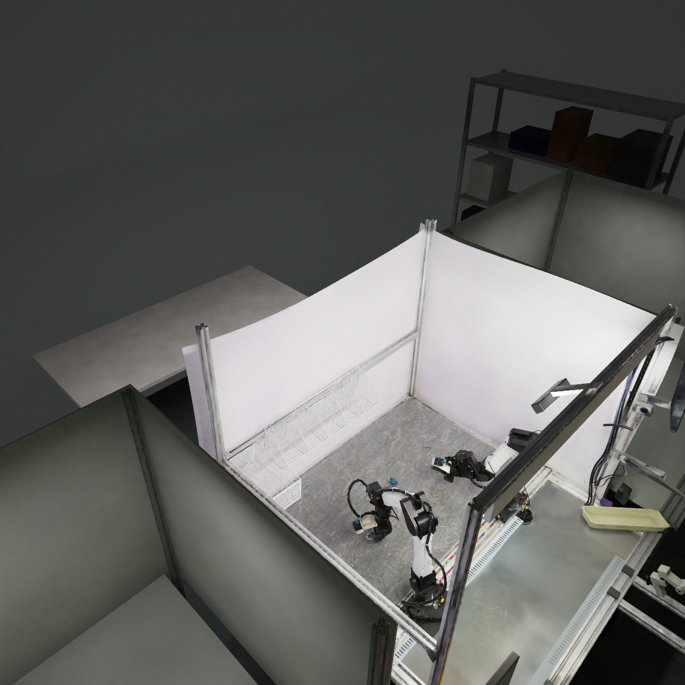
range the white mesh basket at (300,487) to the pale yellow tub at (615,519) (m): 1.36
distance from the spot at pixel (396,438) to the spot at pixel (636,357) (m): 1.26
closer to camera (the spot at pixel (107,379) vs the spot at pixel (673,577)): spot at pixel (673,577)
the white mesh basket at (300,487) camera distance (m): 2.17
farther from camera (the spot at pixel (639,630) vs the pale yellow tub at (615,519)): spot at pixel (639,630)
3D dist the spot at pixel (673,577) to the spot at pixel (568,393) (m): 0.93
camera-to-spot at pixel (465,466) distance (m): 2.45
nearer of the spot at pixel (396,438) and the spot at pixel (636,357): spot at pixel (636,357)
